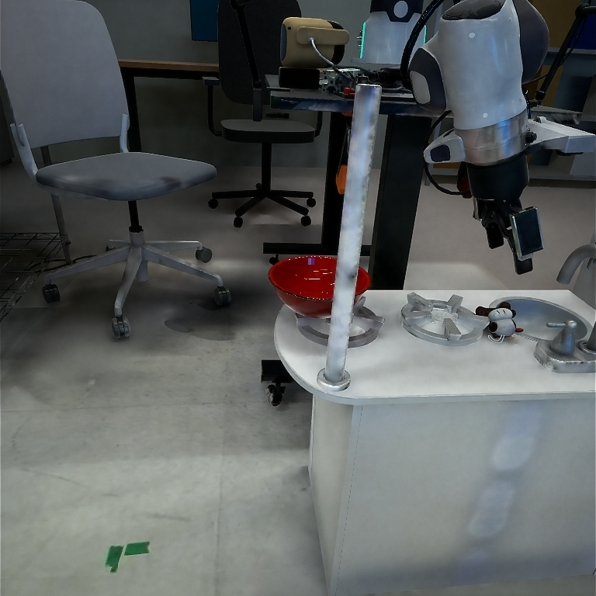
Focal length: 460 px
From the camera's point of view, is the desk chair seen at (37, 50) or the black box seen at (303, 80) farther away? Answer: the desk chair
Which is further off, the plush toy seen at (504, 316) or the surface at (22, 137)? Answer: the surface at (22, 137)
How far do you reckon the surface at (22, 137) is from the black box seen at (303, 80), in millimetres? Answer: 935 mm
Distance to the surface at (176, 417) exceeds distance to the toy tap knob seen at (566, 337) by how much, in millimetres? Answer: 506 mm
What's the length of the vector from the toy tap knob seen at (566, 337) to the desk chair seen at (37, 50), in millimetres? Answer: 1690 mm
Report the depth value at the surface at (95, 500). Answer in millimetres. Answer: 929 mm
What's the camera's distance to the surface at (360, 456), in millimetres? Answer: 635 mm
